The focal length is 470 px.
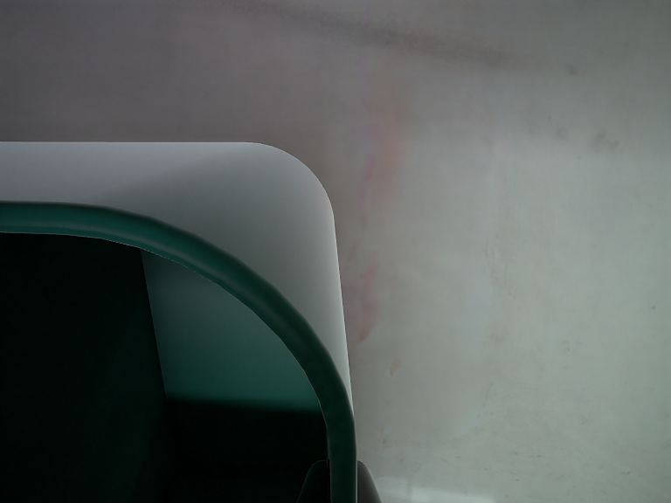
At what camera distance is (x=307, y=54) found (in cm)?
19.2

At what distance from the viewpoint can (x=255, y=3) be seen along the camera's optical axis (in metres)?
0.191

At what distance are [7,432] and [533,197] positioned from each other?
185mm

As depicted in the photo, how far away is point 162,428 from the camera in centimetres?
14.9

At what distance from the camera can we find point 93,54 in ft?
0.653

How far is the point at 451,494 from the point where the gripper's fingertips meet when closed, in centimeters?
14.1

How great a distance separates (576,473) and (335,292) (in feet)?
0.650

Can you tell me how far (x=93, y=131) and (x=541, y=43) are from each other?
0.621ft

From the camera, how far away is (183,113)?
0.199 m

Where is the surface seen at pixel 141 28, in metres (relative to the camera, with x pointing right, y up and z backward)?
(-0.081, 0.094, -0.196)

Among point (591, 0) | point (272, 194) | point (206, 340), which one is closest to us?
point (272, 194)

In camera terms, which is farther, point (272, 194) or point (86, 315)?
point (86, 315)

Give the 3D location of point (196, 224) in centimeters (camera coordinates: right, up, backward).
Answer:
(-1.3, 0.2, -4.3)

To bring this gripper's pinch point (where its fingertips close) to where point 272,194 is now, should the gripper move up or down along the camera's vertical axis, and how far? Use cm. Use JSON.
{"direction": "up", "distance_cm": 5.7}

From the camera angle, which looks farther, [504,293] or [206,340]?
[504,293]

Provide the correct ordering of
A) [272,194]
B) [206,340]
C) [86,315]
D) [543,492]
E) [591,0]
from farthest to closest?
[543,492]
[591,0]
[206,340]
[86,315]
[272,194]

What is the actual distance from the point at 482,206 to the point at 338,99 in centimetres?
7.4

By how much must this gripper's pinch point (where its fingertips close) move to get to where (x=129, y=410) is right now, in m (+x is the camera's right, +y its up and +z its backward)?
(-0.057, 0.005, -0.033)

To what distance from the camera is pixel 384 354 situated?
0.673 feet

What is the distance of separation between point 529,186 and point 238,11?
0.139 metres

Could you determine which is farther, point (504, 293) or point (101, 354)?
point (504, 293)

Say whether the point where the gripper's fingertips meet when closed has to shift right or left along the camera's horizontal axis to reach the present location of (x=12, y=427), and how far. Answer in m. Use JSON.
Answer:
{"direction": "left", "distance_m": 0.060}

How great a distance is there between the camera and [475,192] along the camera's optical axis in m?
0.193

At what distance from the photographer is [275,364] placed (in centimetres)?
14.4

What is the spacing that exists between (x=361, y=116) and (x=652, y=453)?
190mm

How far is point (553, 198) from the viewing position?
19.1 cm

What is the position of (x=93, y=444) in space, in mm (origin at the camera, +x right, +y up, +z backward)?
(-58, -46, -111)
